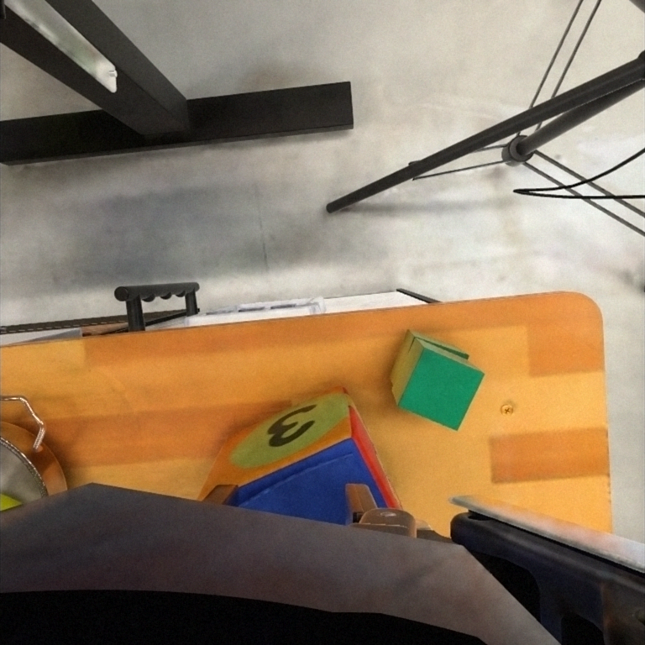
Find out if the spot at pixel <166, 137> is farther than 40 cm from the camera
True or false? true
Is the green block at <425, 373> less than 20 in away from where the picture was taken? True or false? true
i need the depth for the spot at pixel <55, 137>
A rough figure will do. approximately 80 cm
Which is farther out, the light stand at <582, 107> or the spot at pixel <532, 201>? the spot at pixel <532, 201>
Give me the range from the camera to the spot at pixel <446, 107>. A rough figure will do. approximately 80 cm
